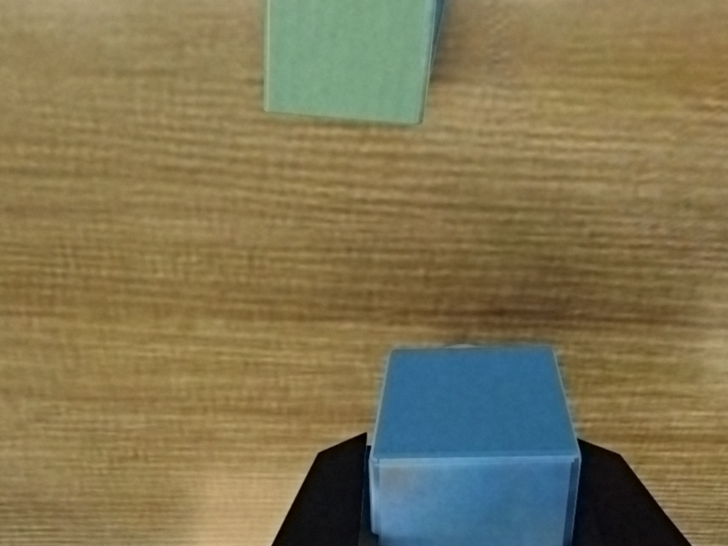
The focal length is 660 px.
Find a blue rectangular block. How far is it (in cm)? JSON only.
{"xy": [455, 431], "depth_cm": 9.4}
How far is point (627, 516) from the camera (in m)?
0.099
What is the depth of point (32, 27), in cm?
17.4
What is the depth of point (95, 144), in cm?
18.7
